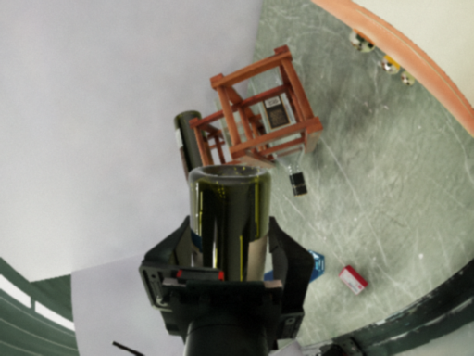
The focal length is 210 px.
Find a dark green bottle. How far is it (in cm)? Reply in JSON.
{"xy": [224, 234], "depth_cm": 15.7}
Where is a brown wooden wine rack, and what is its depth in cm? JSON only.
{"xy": [291, 87], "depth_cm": 34.6}
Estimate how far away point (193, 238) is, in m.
0.175
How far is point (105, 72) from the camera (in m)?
0.398
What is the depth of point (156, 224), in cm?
85.8
